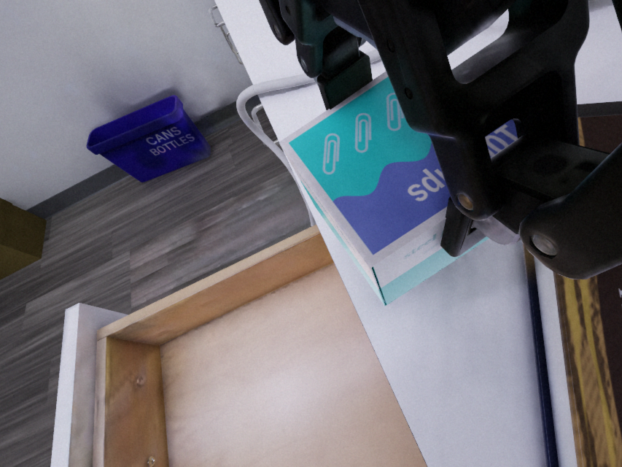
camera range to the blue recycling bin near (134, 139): 56.4 inches
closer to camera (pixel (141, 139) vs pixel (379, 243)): Pixel (379, 243)
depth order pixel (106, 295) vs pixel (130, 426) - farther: Pixel (106, 295)
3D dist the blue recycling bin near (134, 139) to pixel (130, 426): 57.9 inches
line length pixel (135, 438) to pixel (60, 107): 65.2 inches
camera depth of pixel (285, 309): 14.5 inches
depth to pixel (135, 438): 11.9 inches
